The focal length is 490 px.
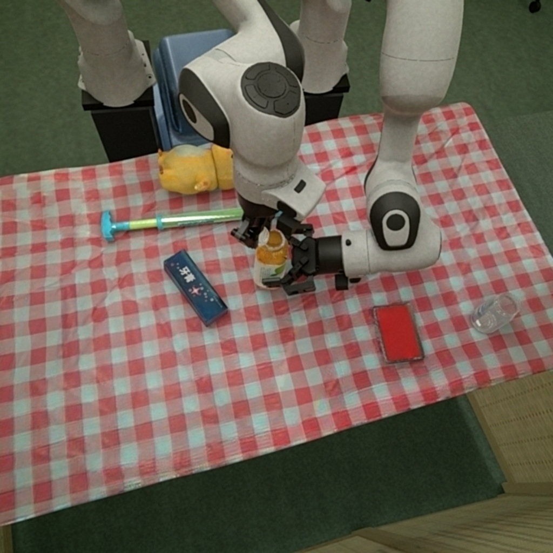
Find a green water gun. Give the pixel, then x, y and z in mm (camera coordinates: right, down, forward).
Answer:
[190, 217], at (-187, -127, 1064)

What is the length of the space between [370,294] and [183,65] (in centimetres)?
74.4

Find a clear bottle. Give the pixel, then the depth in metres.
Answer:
(485, 318), 0.986 metres

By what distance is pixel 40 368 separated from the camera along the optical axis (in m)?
0.939

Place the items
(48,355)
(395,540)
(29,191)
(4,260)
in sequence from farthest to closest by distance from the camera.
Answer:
(395,540), (29,191), (4,260), (48,355)

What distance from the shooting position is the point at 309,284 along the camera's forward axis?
36.54 inches

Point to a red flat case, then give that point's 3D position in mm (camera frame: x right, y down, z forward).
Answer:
(394, 342), at (240, 135, 998)

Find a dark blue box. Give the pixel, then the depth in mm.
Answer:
(203, 289), 989 mm

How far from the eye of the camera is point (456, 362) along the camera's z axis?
3.284 ft

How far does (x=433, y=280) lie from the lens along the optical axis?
1078 mm

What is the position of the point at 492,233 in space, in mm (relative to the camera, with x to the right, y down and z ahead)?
(503, -101, 1139)

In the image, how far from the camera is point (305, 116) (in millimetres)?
1329

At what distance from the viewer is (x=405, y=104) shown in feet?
2.421

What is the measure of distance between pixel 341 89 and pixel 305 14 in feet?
0.751

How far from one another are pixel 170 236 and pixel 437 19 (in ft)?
2.178

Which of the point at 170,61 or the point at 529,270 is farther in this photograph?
the point at 170,61

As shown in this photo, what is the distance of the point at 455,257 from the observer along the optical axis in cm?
110.6

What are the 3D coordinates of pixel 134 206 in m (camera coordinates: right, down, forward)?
(-0.318, -0.158, 1.097)

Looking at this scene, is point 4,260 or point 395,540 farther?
point 395,540

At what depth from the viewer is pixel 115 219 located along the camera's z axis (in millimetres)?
1081

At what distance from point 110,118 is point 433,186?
2.672 feet
